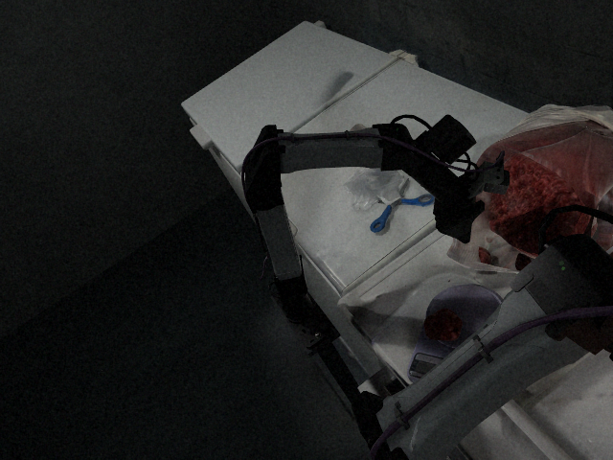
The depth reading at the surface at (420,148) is 1.009 m.
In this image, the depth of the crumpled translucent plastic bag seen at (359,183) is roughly 1.505 m.
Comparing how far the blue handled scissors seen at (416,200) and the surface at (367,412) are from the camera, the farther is the blue handled scissors seen at (416,200).
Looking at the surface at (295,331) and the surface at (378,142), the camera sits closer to the surface at (378,142).
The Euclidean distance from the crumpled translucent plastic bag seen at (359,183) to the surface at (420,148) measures 0.500 m.
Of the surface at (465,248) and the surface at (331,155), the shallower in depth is the surface at (331,155).
